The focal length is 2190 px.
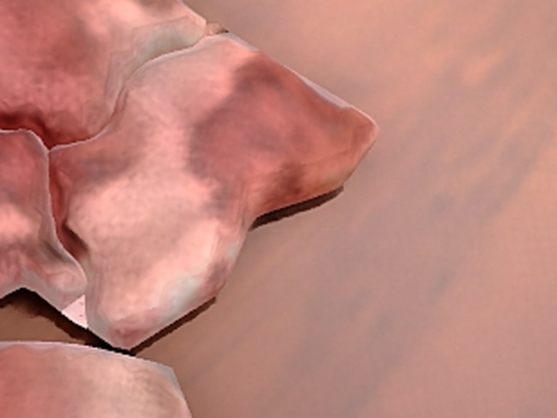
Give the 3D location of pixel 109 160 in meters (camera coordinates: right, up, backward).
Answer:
(-0.022, 0.006, -0.283)

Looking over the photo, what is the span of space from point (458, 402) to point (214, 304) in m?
0.035

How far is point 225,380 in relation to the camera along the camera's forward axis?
0.287 meters

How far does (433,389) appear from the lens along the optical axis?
0.289 metres

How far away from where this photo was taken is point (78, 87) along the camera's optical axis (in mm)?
283

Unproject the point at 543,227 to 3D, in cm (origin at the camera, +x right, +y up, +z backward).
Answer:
(3.6, -0.2, -29.6)

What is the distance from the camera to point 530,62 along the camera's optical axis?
11.85 inches

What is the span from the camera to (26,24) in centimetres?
28.3

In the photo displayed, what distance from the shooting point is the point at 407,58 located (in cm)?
30.0

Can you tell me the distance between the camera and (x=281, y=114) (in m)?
0.285

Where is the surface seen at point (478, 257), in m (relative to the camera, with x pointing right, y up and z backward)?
(0.027, -0.007, -0.294)

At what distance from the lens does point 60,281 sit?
281mm

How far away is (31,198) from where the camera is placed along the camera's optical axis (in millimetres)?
281
